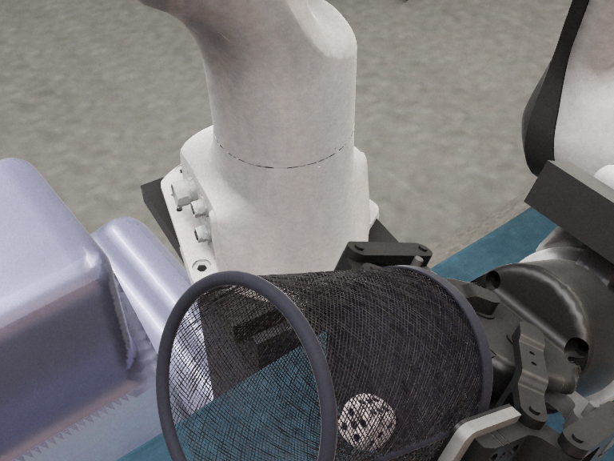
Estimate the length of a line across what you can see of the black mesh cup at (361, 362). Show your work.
Actual span ≈ 12.8 cm
Edge pixels: (156, 362), (492, 362)
Span in the image = 492 - 156 = 336 px
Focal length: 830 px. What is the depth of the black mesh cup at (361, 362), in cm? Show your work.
Distance = focal length × actual span / span in the image = 830 × 12.8 / 336 = 31.6 cm
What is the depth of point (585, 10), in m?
0.455
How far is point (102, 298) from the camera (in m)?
0.743
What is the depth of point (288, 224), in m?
0.645
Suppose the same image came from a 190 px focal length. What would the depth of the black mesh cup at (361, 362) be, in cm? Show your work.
Distance = focal length × actual span / span in the image = 190 × 12.8 / 336 = 7.2 cm
